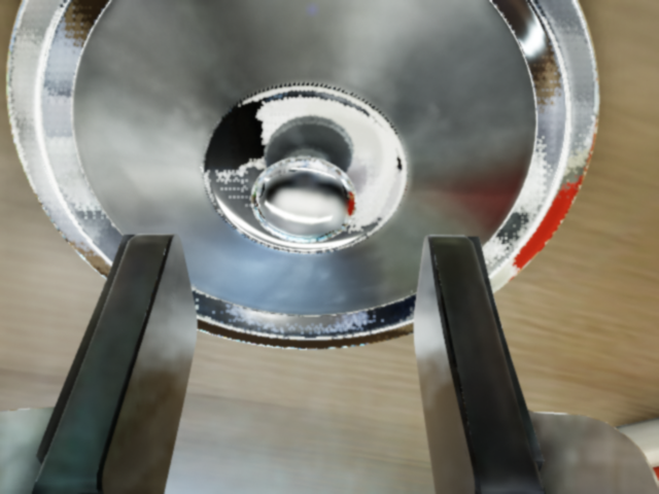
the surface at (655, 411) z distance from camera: 158 mm
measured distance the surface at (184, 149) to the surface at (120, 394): 49 mm
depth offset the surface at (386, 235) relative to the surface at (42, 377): -37 mm
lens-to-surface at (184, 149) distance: 98 mm
